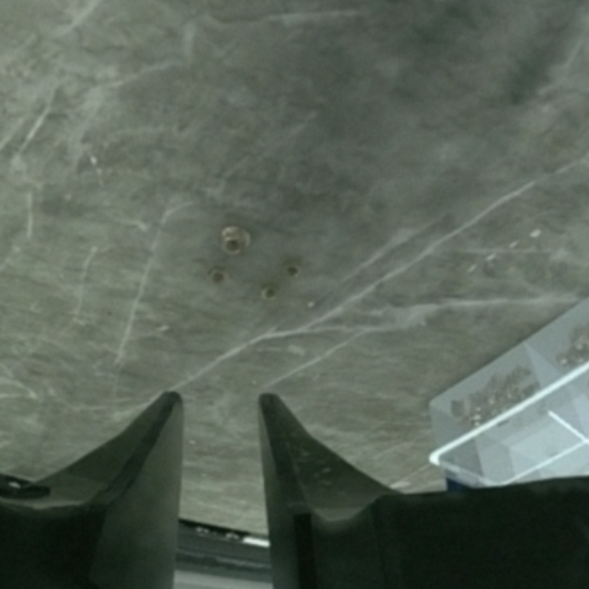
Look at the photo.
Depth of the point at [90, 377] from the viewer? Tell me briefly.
About 24.0 cm.
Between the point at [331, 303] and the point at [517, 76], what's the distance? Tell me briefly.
11.4 cm or so.
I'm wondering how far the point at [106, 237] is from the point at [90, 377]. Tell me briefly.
Best guess: 9.0 cm.
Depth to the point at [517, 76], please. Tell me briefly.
I'd say 14.8 cm.
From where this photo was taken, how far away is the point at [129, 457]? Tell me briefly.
I'd estimate 8.8 cm.
